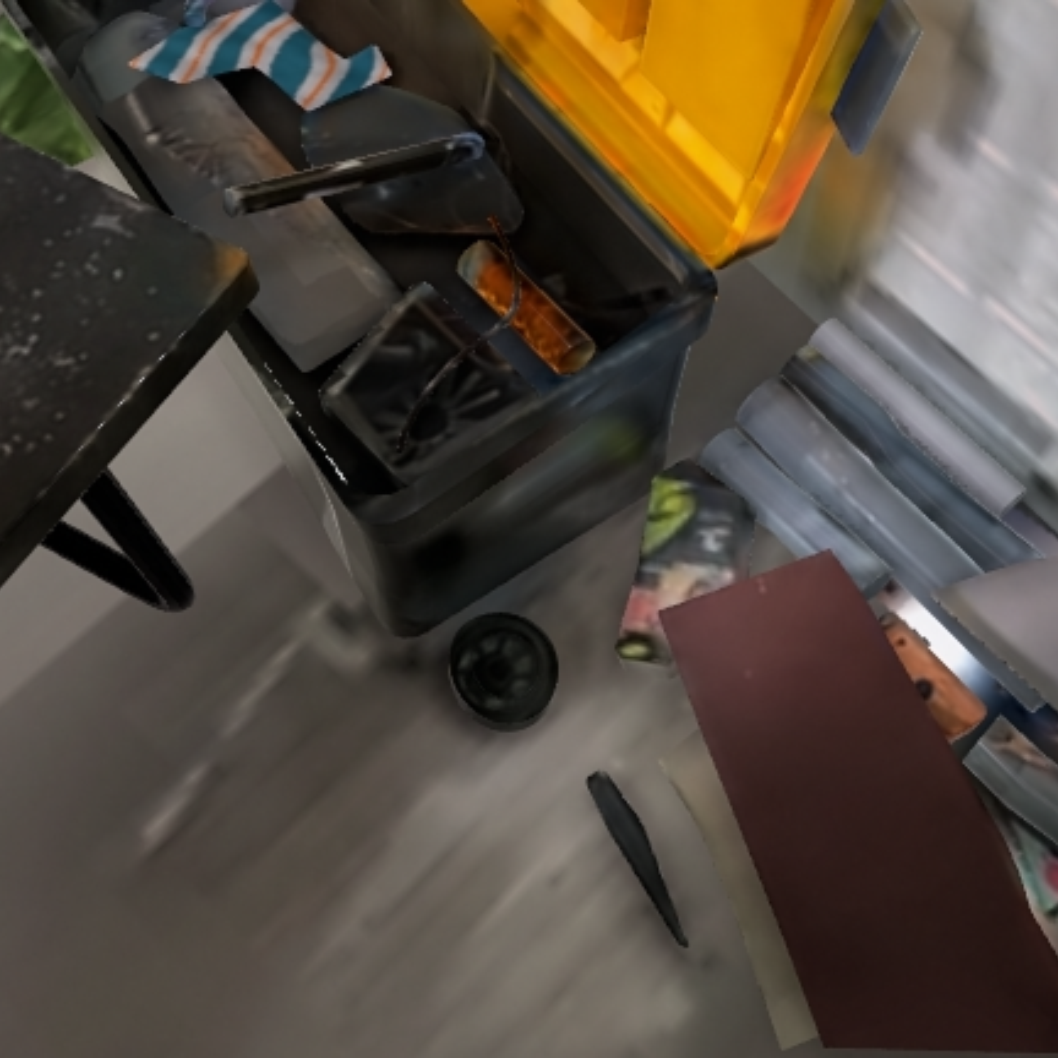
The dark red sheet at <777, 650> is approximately 10.7 cm in width.
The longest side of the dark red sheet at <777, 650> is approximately 22.7 cm.
